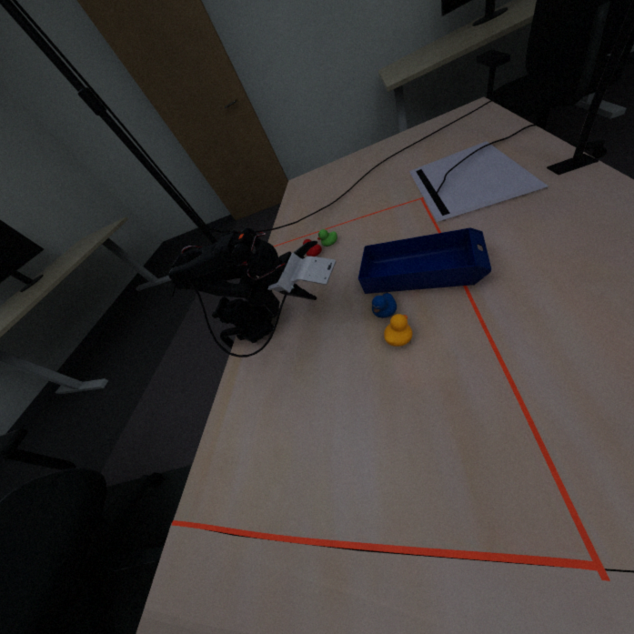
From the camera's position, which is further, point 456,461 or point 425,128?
point 425,128

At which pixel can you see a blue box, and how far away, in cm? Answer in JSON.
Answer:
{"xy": [393, 268], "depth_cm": 50.7}

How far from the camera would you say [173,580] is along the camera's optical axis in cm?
33.5

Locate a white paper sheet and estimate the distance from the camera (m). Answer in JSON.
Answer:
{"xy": [482, 183], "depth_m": 0.558}

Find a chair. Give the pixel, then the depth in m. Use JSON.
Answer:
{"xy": [14, 543], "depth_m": 0.831}

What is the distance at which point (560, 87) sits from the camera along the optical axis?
1.158 metres

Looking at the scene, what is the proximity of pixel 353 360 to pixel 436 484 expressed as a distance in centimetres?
19.4

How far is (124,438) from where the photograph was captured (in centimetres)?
159.5

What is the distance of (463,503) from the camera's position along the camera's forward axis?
26.6cm

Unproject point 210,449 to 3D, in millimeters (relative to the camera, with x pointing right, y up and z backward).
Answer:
(-183, -225, -429)

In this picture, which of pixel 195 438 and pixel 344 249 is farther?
pixel 195 438

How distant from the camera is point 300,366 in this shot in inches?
18.01

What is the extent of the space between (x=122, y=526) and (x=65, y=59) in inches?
62.69

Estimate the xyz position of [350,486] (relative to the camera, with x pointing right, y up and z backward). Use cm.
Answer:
(4.3, -21.2, -31.6)

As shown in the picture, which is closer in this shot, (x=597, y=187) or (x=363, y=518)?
(x=363, y=518)

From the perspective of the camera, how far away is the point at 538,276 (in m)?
0.377

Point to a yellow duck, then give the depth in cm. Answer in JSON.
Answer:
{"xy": [395, 337], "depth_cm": 39.1}

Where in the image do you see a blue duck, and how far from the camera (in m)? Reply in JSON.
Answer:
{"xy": [379, 306], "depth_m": 0.423}

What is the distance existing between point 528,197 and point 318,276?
472 mm

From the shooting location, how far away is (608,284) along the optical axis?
331 mm

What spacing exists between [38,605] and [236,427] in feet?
2.890

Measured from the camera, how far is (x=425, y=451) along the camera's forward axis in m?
0.306
